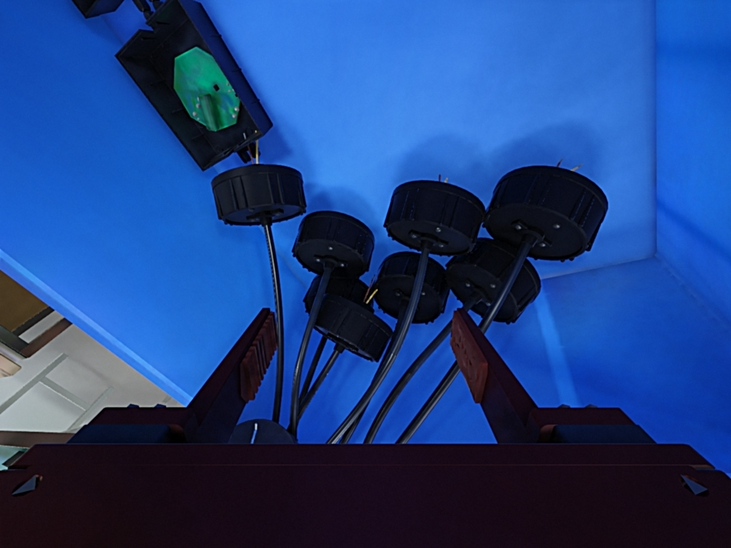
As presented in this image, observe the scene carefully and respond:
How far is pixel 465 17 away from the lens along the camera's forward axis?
183 mm

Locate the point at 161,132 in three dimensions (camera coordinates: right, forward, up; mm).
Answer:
(-163, 248, 114)

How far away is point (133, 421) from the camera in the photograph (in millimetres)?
84

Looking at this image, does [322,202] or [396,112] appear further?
[322,202]

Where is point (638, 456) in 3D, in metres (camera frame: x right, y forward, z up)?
(0.063, 0.071, -0.042)

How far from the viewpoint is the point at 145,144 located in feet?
0.77

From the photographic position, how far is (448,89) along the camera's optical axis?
20.8 cm

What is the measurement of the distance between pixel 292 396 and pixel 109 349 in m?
0.12

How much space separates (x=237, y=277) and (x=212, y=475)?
0.758 feet

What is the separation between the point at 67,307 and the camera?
0.570 ft

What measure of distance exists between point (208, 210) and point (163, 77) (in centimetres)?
10.6

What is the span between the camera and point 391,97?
21.8 cm

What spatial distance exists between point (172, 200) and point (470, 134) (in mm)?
232

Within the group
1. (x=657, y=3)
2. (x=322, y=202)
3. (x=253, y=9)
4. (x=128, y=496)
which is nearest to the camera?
(x=128, y=496)

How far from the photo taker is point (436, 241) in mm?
227

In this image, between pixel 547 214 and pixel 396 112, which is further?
pixel 396 112

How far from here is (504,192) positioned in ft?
0.67

